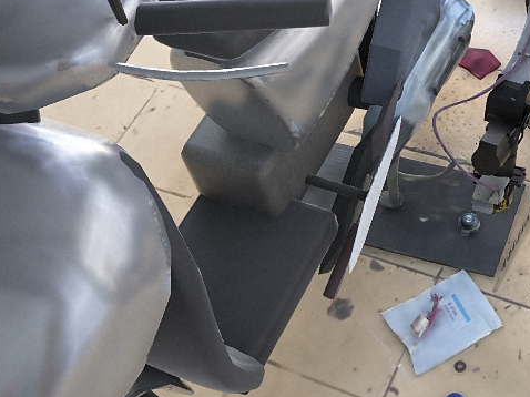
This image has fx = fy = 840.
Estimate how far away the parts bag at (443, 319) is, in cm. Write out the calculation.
Actual span: about 19.1 cm
Edge pixels: (403, 342), (484, 296)
Span in pixels = sqrt((484 - 403)^2 + (342 - 296)^2) = 93 px
Depth = focal length * actual span / span in pixels = 840 * 19.1 / 93 = 172.5 cm
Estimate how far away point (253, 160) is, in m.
1.421
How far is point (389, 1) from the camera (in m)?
1.612
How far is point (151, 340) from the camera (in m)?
0.928
